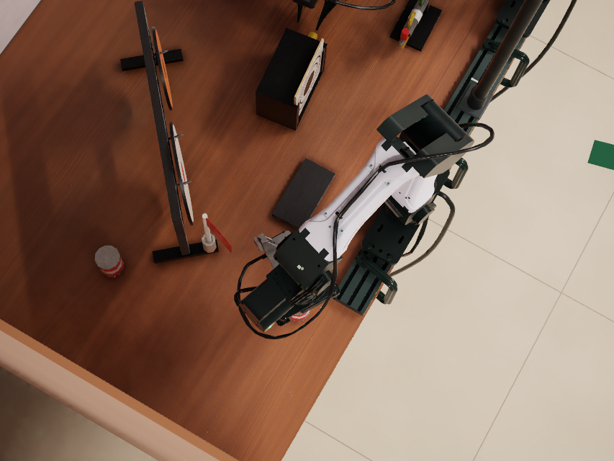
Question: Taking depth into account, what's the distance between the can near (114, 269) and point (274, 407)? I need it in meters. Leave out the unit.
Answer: 0.35

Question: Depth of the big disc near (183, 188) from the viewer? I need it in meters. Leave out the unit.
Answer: 1.61

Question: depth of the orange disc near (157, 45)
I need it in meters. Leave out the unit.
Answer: 1.68

